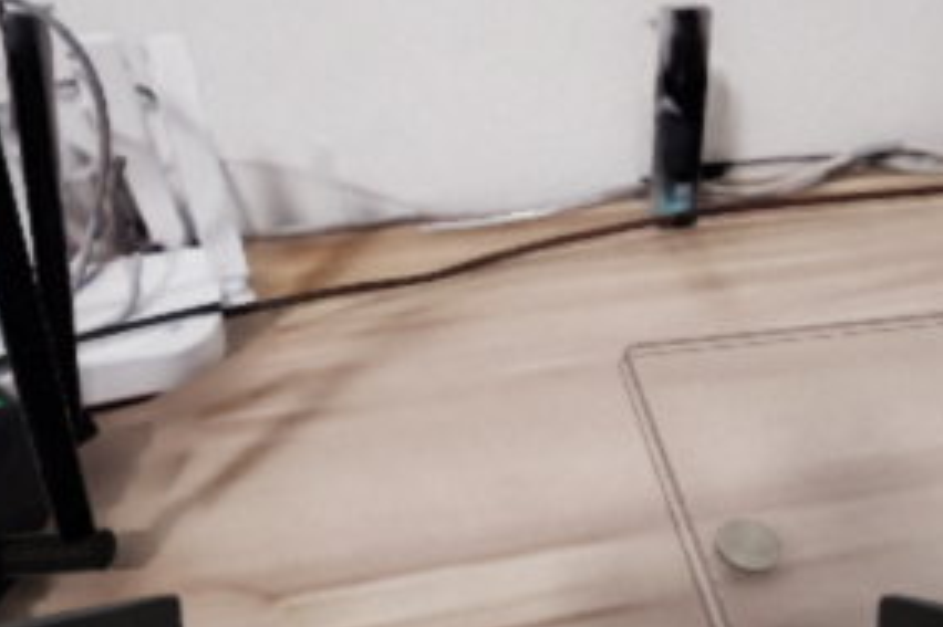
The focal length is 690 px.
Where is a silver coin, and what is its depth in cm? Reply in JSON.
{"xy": [752, 552], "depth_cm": 26.7}
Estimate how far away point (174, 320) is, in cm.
37.9
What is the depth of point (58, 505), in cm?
25.5
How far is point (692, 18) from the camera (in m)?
0.450
